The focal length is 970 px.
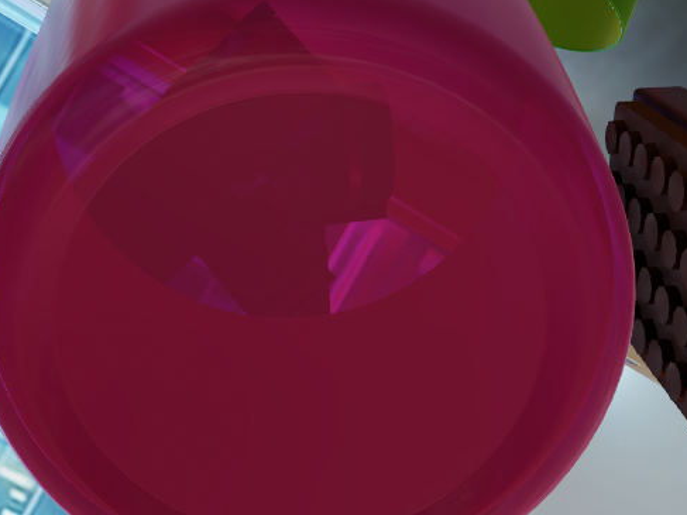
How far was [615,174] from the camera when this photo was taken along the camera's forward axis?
0.301ft

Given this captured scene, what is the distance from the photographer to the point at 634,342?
8.6 centimetres

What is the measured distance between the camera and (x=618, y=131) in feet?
0.29

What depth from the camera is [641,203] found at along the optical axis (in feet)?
0.28

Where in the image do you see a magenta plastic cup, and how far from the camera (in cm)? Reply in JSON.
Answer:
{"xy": [226, 79], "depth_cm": 6.6}

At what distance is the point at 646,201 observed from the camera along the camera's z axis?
85 millimetres
